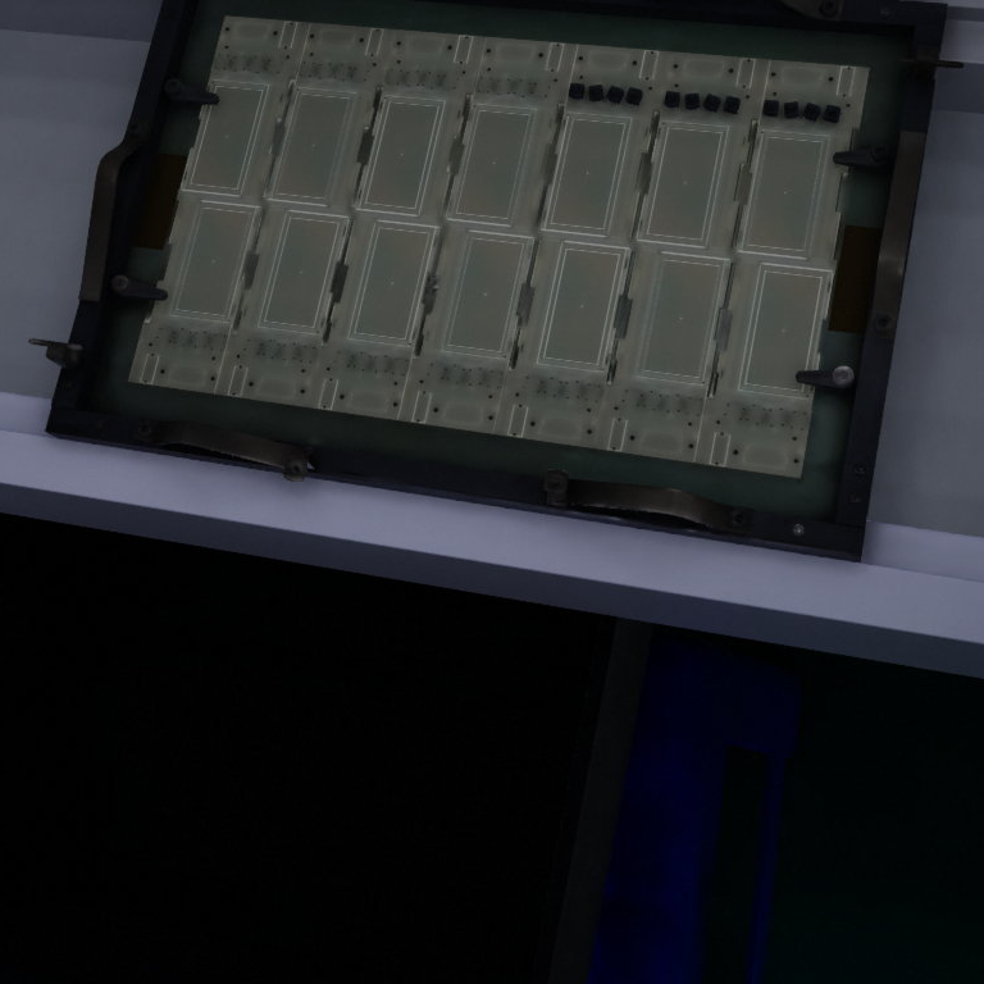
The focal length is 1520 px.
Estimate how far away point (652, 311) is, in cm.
65.5
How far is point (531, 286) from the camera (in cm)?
66.9
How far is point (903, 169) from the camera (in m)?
0.632
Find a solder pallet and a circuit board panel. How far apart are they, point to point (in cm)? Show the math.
Solder pallet: at (180, 74), depth ≈ 73.3 cm
Circuit board panel: at (472, 354), depth ≈ 66.6 cm
Gap in the image plane ≈ 20.1 cm
Depth gap = 73.3 − 66.6 = 6.7 cm
Distance = √(gap in the image plane² + depth gap²) = √(20.1² + 6.7²) = 21.2 cm
